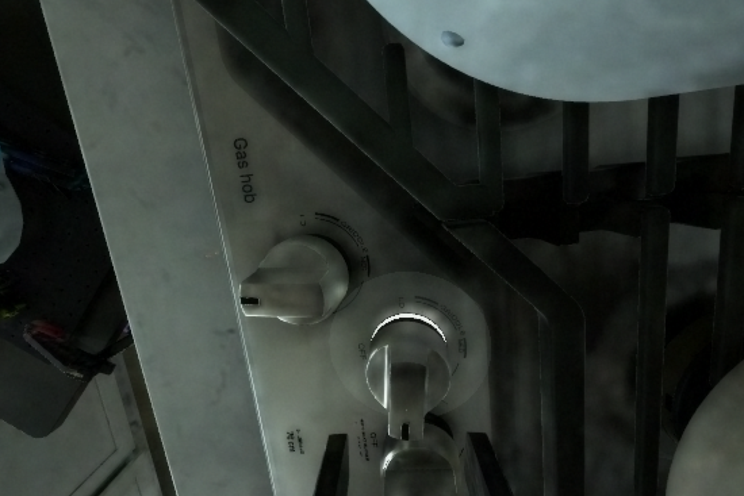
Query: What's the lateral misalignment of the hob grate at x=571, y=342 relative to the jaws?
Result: Something like 7.4 cm right.
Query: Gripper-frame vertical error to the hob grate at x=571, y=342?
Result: Just 2.8 cm up.
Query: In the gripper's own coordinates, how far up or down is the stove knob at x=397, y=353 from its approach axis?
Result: Just 2.4 cm up.
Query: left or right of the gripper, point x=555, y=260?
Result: For point x=555, y=260, it's right.
